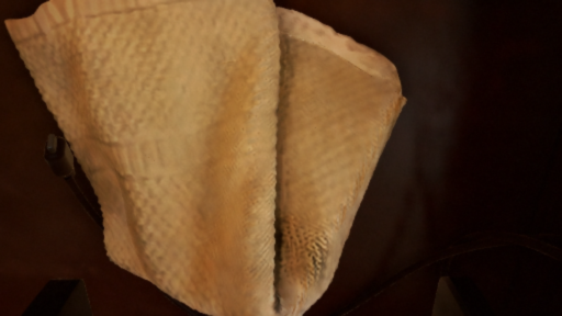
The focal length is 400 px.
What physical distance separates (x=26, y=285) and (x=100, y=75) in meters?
0.168

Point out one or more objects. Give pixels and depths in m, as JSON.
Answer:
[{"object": "black cable", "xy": [465, 244], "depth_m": 0.187}]

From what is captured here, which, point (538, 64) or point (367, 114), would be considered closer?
point (367, 114)

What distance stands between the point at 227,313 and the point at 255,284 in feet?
0.062

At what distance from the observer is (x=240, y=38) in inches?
6.35

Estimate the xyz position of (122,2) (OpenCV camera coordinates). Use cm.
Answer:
(-6.2, -6.1, 15.6)

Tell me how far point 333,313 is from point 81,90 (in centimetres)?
19.6

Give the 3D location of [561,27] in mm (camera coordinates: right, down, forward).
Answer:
(131, -61, 185)

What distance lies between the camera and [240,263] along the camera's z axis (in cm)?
15.0

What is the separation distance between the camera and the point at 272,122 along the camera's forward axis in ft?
0.535

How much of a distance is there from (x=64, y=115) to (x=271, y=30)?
10.7 cm

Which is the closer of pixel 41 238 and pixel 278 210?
pixel 278 210

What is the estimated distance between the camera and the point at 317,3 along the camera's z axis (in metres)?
0.181

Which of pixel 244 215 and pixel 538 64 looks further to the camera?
pixel 538 64

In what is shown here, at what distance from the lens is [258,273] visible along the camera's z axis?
14.8cm

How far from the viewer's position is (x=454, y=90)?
0.647ft

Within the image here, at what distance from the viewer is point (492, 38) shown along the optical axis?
0.614ft

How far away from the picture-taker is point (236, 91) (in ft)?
0.538
